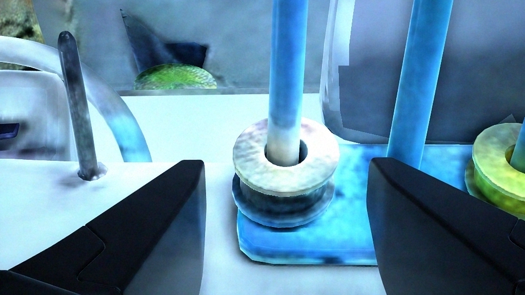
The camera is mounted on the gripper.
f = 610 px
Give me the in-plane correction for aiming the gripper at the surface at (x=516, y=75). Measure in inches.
2.0 right and 0.5 up
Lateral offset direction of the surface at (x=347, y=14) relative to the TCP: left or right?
right
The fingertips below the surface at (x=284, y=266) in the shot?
no
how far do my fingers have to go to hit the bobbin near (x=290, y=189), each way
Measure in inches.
0.0 right, 0.1 down and 0.2 forward
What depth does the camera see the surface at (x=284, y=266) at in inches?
5.0
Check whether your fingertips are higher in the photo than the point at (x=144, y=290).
yes
